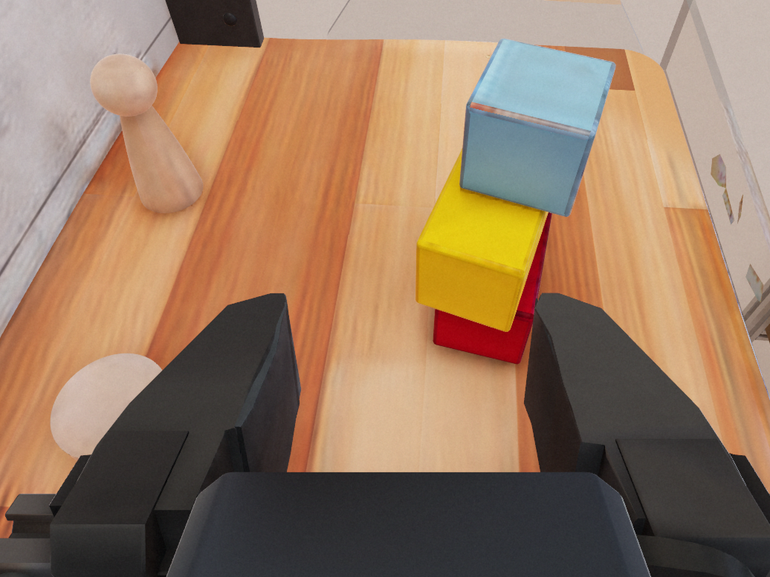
Q1. What distance separates the blue cube located at (550, 126) from the camera?
[1] 7 centimeters
[2] 13 centimeters
A1. [2] 13 centimeters

Q2. how far is the yellow block located at (462, 266) away from the gripper tips
[1] 3 centimeters
[2] 4 centimeters
[3] 6 centimeters
[4] 2 centimeters
A2. [2] 4 centimeters

Q3. In gripper-forward terms, how far away is the wooden pin located at (167, 179) from the tips?
[1] 12 centimeters
[2] 22 centimeters
[3] 40 centimeters
A3. [1] 12 centimeters

Q4. How close are the fingertips to the point at (654, 353), distance-wise?
[1] 35 centimeters
[2] 25 centimeters
[3] 17 centimeters
[4] 12 centimeters
A4. [4] 12 centimeters

Q5. gripper axis vs the wooden pin located at (167, 179): inside 4.7 centimeters?
[1] No
[2] Yes
A5. [1] No

Q6. The blue cube located at (550, 126) is on the left or the right of the end effector?
[1] right
[2] left
A6. [1] right

